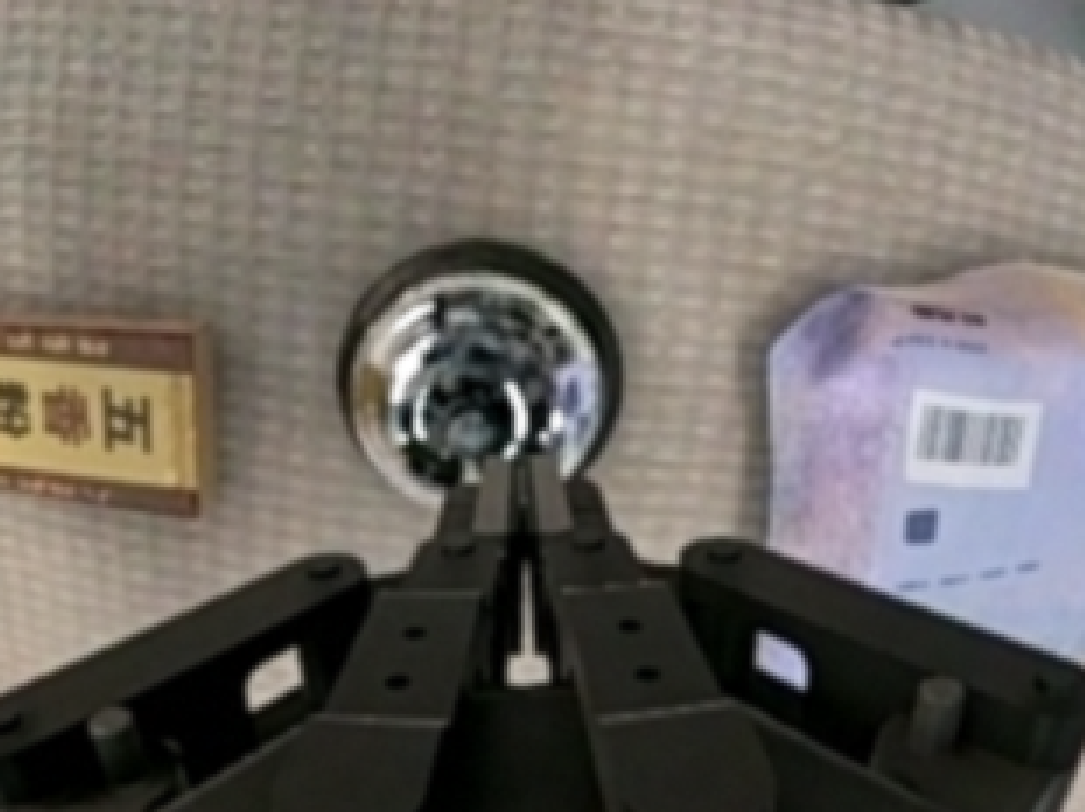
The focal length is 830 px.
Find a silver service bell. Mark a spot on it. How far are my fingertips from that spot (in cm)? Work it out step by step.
Where the fingertips would meet: at (524, 517), depth ≈ 15.3 cm
Silver service bell: at (404, 390), depth ≈ 20.5 cm
Ahead = object depth - fingertip depth = 20.5 - 15.3 = 5.2 cm
Right of the fingertips ≈ -2.9 cm
Down from the fingertips ≈ -2.3 cm
Straight-line distance = sqrt(ahead^2 + right^2 + down^2) = sqrt(5.2^2 + (-2.9)^2 + (-2.3)^2) = 6.4 cm
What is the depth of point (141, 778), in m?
0.076
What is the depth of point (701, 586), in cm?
10.4
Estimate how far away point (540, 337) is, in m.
0.210
